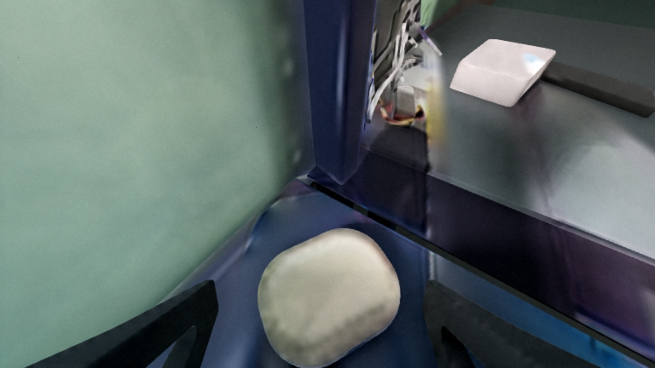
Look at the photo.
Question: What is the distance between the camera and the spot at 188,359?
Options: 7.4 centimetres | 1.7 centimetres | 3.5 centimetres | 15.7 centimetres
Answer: 7.4 centimetres

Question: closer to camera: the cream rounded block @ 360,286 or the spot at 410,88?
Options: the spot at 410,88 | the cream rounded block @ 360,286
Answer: the cream rounded block @ 360,286

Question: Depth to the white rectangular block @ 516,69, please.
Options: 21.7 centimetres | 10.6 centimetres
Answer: 21.7 centimetres

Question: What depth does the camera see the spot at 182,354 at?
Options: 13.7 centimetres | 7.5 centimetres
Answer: 7.5 centimetres

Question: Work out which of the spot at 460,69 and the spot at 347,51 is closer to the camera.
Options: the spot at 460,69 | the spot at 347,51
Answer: the spot at 347,51

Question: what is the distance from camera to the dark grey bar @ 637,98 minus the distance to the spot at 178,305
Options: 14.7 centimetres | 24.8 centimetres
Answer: 14.7 centimetres

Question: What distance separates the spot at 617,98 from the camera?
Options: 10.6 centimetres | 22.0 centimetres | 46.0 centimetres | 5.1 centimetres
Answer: 22.0 centimetres

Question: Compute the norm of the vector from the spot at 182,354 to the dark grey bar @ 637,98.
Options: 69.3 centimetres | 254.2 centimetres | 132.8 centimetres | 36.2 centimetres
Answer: 36.2 centimetres

